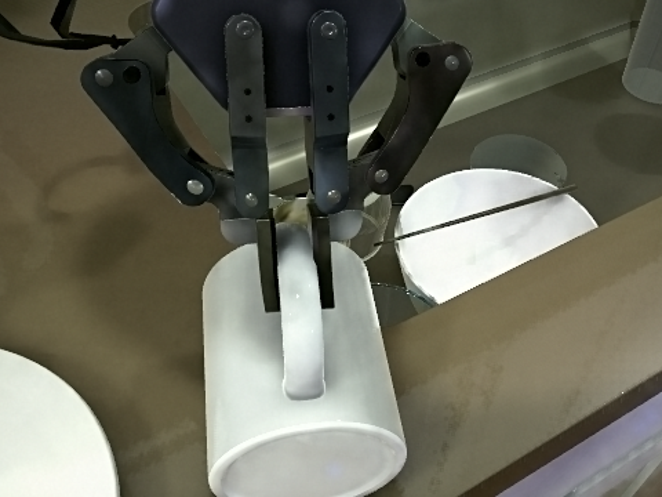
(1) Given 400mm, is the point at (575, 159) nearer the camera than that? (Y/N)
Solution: N
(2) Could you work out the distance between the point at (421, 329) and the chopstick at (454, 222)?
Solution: ~229mm
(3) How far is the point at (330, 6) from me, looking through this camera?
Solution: ~241mm
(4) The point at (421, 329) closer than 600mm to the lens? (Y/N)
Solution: Y
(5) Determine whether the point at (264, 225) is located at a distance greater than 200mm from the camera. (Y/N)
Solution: Y
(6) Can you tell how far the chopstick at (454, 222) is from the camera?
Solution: ~607mm
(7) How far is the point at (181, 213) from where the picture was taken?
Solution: ~450mm
